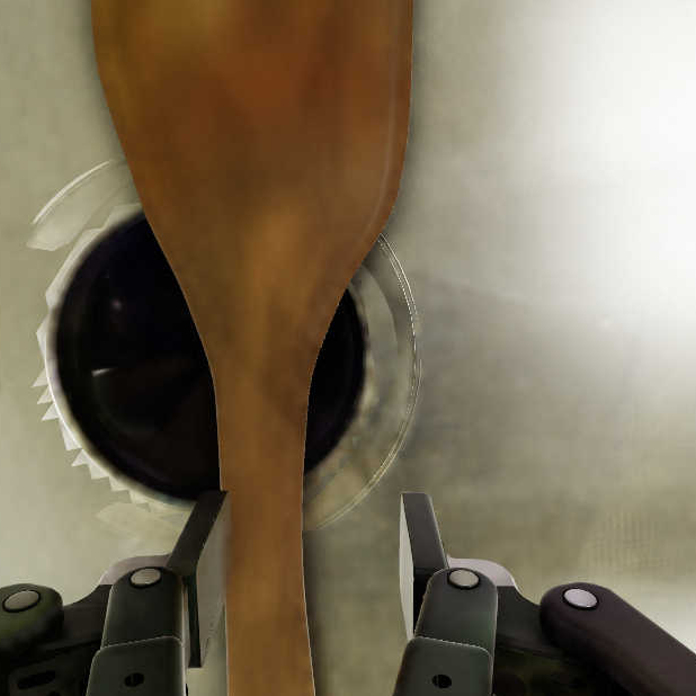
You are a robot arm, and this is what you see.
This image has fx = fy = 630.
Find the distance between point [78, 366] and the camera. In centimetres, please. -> Estimated at 18 centimetres.
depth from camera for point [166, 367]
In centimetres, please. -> Looks like 19 centimetres.
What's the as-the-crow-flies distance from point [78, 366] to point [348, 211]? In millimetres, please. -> My estimate is 91 millimetres.
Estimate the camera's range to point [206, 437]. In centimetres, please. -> Estimated at 19 centimetres.
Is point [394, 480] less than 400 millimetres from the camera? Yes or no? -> Yes
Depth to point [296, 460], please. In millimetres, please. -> Roughly 169 millimetres from the viewpoint.
